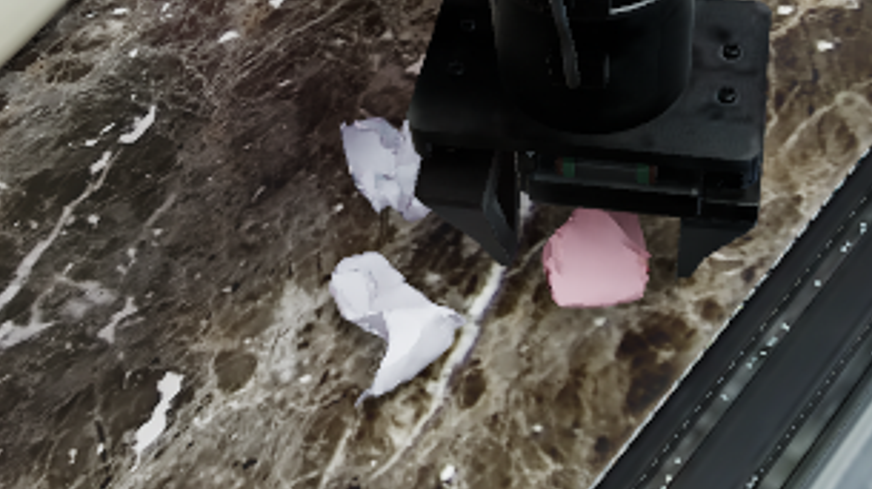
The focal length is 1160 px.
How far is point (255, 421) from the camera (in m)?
0.401
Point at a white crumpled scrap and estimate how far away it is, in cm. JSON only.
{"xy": [427, 336], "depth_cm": 39.3}
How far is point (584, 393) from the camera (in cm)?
40.4
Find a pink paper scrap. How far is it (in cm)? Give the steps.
Location: (578, 250)
Edge pixels: (543, 258), (648, 258)
Apparent size = 648 − 543 = 105 px
True size ≈ 3.9 cm
Depth = focal length × true size ÷ apparent size = 1160 × 3.9 ÷ 105 = 43.1 cm
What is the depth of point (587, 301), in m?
0.416
